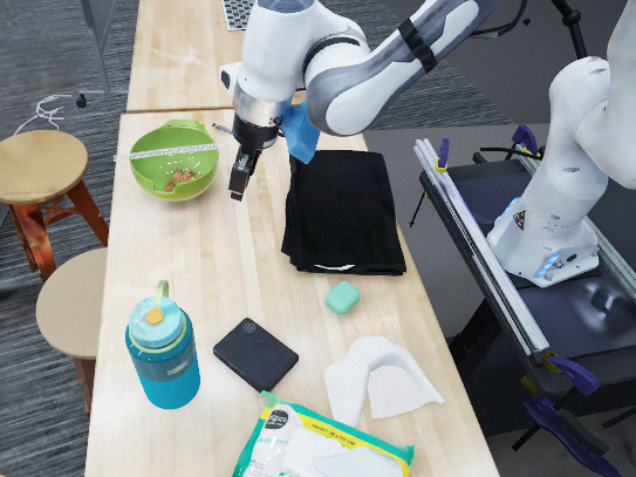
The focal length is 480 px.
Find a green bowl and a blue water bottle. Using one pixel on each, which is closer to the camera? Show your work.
Green bowl: at (150, 172), depth ≈ 107.0 cm
Blue water bottle: at (176, 363), depth ≈ 64.3 cm
Compare the depths: 64.3 < 107.0
Closer to the camera: blue water bottle
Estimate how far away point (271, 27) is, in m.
0.600
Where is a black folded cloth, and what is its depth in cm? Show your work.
Pixel: (328, 217)
Edges: (284, 210), (395, 214)
Size in pixels = √((395 − 284)² + (214 − 210)²) = 111 px
Physical size ≈ 23.2 cm
Distance from the camera = focal length × physical size ÷ size in pixels = 480 × 23.2 ÷ 111 = 100.3 cm
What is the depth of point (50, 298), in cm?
126.2
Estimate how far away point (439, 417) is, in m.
0.763
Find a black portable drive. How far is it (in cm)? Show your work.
Pixel: (271, 358)
Edges: (229, 332), (283, 377)
Size in pixels = √((283 − 229)² + (377 − 332)²) = 70 px
Physical size ≈ 12.0 cm
Distance from the camera = focal length × physical size ÷ size in pixels = 480 × 12.0 ÷ 70 = 82.3 cm
